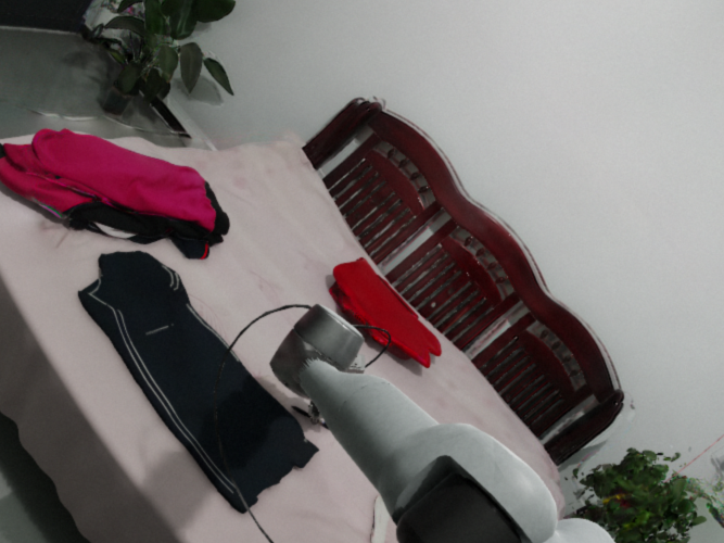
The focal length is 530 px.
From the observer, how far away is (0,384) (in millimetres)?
987

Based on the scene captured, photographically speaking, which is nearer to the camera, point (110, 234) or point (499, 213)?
point (110, 234)

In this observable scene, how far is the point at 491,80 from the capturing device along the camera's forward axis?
80.80 inches

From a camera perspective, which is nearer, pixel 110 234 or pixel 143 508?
pixel 143 508

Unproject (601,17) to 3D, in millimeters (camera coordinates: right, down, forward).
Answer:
(954, -1037, 1805)

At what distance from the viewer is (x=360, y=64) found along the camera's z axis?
2.27m

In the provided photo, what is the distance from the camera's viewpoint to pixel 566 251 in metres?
2.06

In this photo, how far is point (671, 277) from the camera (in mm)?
1881

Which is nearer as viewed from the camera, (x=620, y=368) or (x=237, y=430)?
(x=237, y=430)

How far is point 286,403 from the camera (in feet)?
4.04

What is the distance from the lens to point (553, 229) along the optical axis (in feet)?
6.77

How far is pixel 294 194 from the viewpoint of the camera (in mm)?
1977

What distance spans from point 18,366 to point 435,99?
6.107ft

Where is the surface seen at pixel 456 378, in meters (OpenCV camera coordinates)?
(0.355, 0.396, 1.917)

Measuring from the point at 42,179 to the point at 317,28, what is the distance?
167.2 cm

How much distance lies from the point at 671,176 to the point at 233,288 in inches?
66.00

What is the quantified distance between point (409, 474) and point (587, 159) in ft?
6.15
